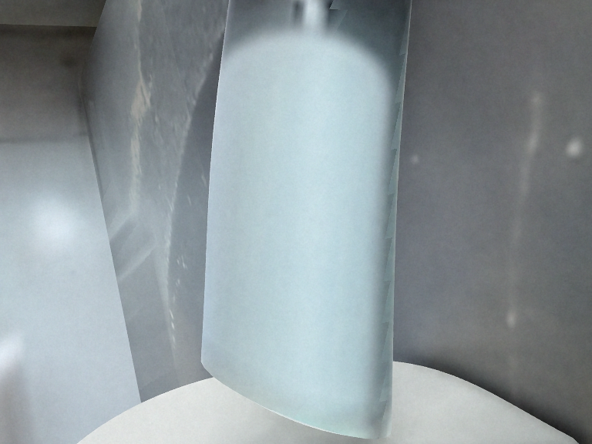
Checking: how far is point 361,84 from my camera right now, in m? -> 0.082
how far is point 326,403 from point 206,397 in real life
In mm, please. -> 48
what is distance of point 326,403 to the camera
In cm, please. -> 9.3
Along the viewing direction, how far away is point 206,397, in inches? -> 5.3
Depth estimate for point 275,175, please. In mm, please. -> 86
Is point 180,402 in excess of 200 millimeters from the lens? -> no
